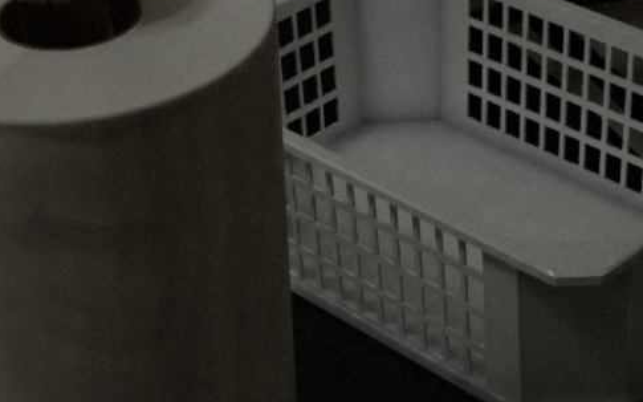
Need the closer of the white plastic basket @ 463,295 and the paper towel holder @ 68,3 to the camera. the paper towel holder
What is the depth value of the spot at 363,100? approximately 1.04 m
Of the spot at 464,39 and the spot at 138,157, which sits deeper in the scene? the spot at 464,39
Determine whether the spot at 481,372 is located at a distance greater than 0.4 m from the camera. yep
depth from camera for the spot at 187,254 approximately 0.55 m
